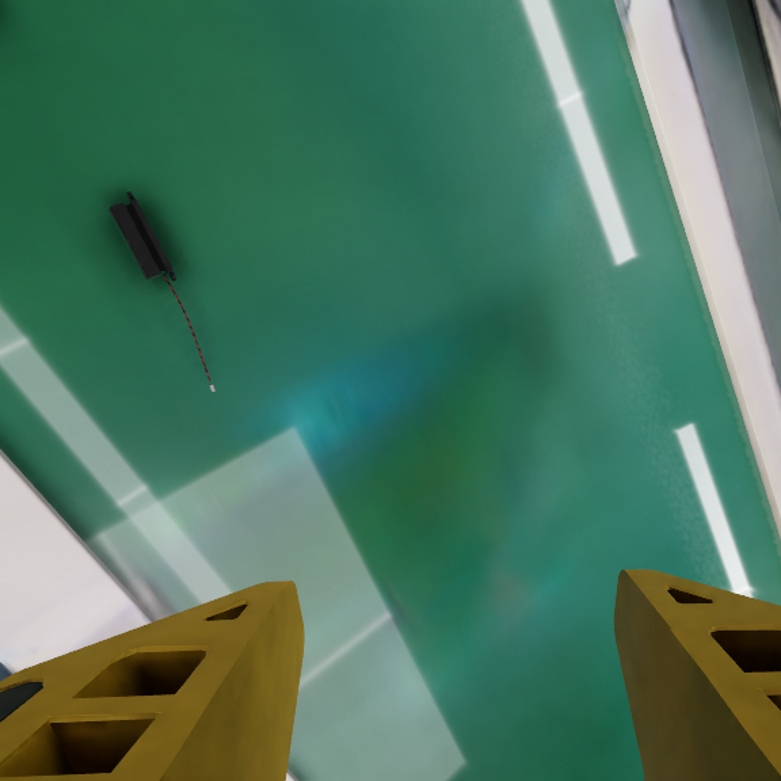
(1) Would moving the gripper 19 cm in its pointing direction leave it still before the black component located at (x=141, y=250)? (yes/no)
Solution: No
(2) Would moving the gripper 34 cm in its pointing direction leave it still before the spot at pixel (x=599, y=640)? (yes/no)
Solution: No
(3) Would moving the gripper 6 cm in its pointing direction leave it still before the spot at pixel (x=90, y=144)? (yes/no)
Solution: Yes
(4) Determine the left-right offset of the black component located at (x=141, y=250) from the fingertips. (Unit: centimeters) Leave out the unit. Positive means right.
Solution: -10.7
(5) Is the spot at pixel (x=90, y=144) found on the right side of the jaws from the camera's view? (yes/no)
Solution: No
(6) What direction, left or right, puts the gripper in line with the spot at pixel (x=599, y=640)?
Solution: right
